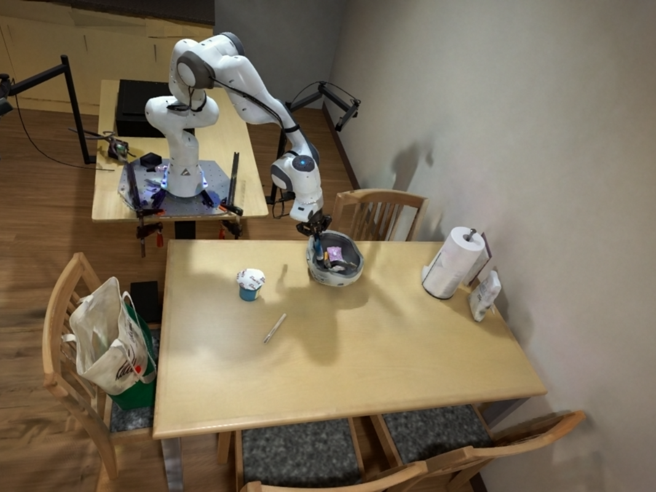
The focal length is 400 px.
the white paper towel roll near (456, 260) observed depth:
1.52 meters
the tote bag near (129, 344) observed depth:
1.23 meters
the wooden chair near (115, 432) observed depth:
1.33 meters
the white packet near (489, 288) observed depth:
1.54 meters
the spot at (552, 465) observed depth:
1.50 meters
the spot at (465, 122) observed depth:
2.02 meters
